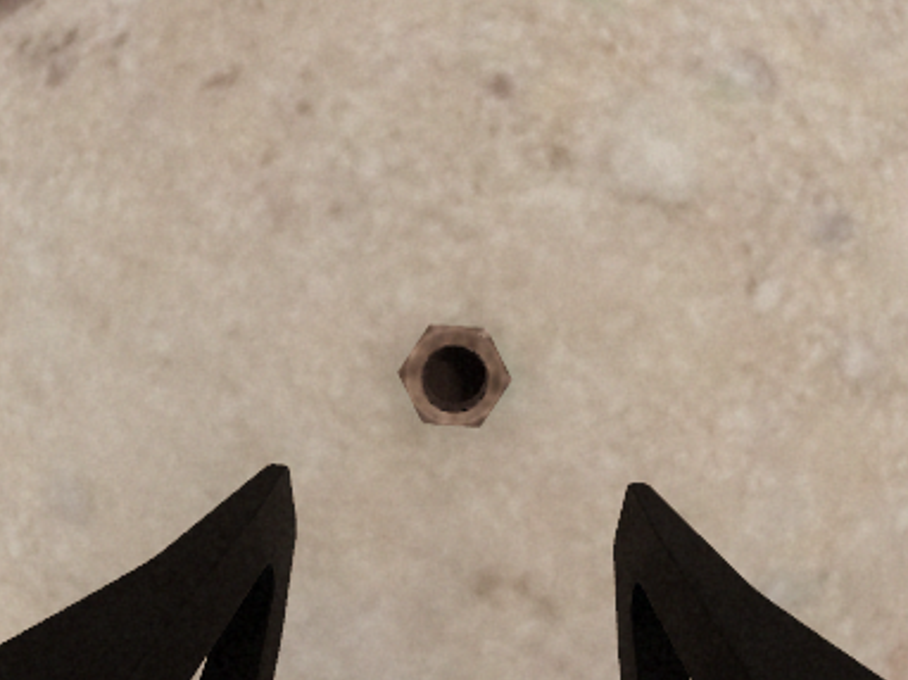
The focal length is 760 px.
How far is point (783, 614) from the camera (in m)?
0.07
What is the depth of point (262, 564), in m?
0.09
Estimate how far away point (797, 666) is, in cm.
5.9
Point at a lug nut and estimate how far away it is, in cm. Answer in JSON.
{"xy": [450, 379], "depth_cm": 15.2}
